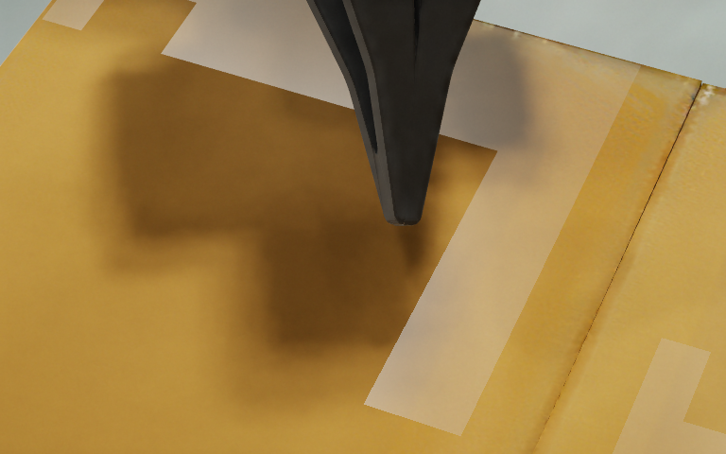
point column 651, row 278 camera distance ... 48.7 cm.
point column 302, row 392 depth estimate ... 46.6 cm.
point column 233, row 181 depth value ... 50.9 cm.
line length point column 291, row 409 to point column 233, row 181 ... 6.9 cm.
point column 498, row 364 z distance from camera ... 47.1 cm.
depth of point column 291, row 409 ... 46.3 cm.
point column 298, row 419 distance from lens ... 46.1 cm.
